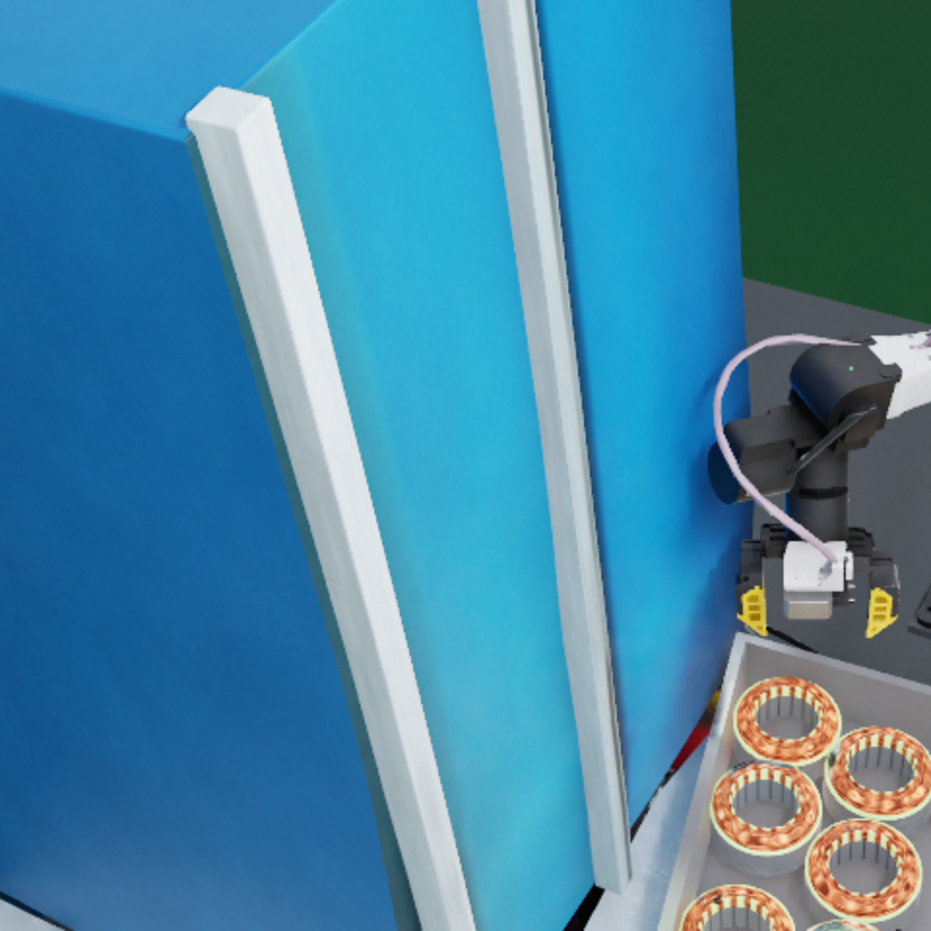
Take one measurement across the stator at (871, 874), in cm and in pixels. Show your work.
True size ≈ 11.1 cm
Opposite edges: (805, 874), (921, 874)
Size in the image = 921 − 805 = 116 px
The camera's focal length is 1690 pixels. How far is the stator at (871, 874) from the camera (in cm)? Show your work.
Distance = focal length × true size / size in the image = 1690 × 11.1 / 116 = 161.7 cm
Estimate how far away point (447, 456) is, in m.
1.129
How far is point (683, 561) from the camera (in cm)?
160.2
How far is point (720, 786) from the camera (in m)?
1.715
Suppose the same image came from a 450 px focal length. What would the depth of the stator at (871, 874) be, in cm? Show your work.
Distance = focal length × true size / size in the image = 450 × 11.1 / 116 = 43.1 cm
